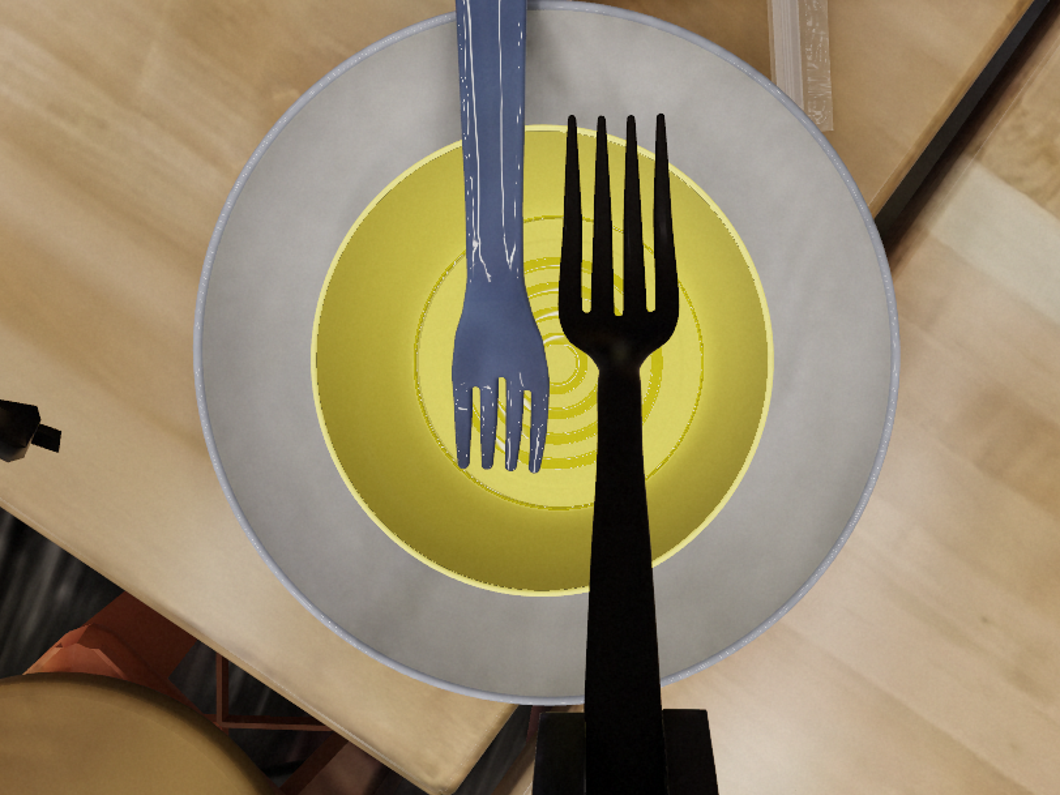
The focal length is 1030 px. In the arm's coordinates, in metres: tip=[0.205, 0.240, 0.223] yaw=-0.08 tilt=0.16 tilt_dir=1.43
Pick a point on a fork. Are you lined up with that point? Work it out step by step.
Fork: at (486, 353)
Spot straight below the gripper: (611, 556)
Gap right in the picture ≈ -0.035 m
Gap up in the picture ≈ 0.059 m
Picture right, in the arm's axes = (cos(yaw), sin(yaw)) = (cos(-0.08), sin(-0.08)) = (0.997, -0.080)
Picture up, in the arm's axes = (-sin(yaw), cos(yaw)) = (0.080, 0.997)
Move = gap right * picture right + gap up * picture up = -0.035 * (0.997, -0.080) + 0.059 * (0.080, 0.997) = (-0.030, 0.062) m
Target = tip + move = (0.205, 0.240) + (-0.030, 0.062) = (0.175, 0.302) m
Distance to move = sqrt((-0.030)^2 + 0.062^2) = 0.069 m
Lined up (within 0.02 m)? 0.069 >= 0.02, so no
